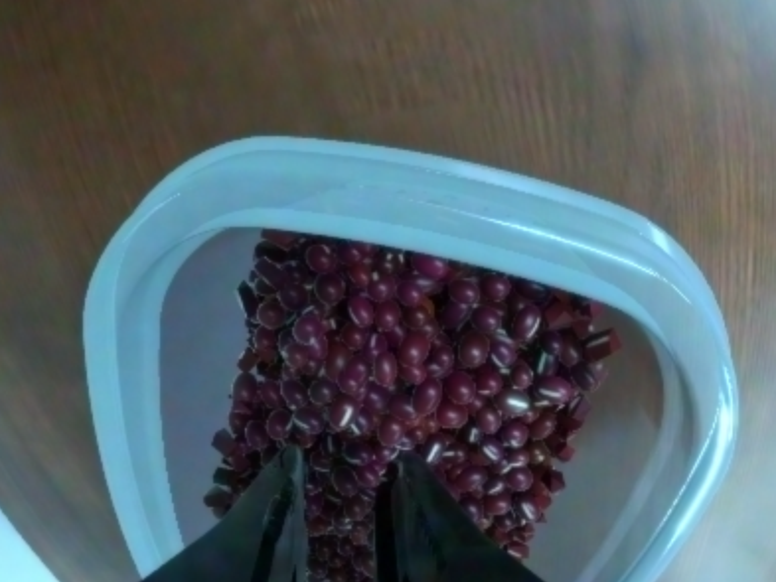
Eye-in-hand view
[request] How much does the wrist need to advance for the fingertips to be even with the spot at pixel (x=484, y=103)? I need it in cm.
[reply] ~5.7 centimeters
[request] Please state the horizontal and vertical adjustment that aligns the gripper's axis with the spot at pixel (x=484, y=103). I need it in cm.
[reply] right: 3.4 centimeters, up: 6.6 centimeters
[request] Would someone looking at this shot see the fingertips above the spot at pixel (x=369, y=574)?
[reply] yes
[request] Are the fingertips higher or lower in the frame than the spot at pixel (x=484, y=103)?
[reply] lower
